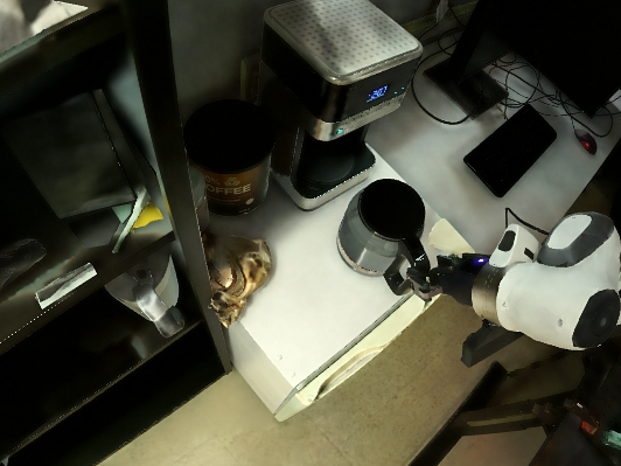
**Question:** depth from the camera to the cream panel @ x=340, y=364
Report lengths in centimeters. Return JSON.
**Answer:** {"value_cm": 74.6}

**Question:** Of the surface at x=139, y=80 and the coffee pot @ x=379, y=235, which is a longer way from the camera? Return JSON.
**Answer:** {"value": "coffee pot @ x=379, y=235"}

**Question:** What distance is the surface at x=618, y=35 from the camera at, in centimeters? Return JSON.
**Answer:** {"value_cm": 112.7}

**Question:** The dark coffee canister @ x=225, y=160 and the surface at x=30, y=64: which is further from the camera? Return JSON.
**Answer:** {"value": "dark coffee canister @ x=225, y=160"}

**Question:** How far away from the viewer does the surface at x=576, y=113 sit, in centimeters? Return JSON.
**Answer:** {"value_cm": 140.6}

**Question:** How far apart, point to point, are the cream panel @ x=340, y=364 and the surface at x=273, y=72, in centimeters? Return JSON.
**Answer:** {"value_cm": 51.9}

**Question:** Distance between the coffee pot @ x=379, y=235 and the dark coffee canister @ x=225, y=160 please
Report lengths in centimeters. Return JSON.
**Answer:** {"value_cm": 28.9}

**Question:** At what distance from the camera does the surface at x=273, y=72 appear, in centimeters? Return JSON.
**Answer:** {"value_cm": 67.5}

